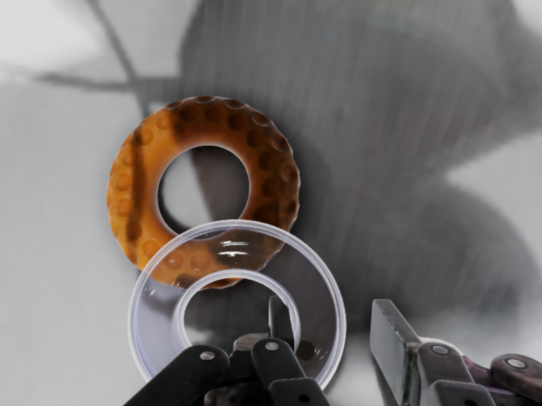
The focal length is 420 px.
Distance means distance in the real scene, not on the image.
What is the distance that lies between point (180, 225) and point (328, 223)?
0.228ft

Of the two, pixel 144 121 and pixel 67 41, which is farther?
pixel 67 41

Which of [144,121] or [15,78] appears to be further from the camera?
[15,78]

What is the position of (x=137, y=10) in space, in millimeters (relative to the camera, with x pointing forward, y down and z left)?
(222, -105, 73)

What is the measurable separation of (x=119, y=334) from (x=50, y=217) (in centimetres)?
7.0

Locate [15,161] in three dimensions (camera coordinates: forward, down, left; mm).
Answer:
(214, -22, 136)

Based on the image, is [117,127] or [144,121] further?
[117,127]

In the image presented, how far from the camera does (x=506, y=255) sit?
0.587ft

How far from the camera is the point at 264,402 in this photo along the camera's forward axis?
118 mm

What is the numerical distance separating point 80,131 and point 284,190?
0.386 ft

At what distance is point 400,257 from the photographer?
0.184 meters

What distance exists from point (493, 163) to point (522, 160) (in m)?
0.012

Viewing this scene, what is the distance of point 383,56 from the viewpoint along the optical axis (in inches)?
7.92

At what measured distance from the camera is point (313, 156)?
0.196 meters

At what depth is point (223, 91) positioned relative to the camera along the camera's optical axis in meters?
0.207

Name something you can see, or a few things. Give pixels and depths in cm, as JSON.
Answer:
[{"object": "orange donut toy", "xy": [169, 125], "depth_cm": 18.3}]

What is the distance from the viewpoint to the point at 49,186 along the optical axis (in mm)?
209

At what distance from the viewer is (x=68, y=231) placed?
20.3 cm
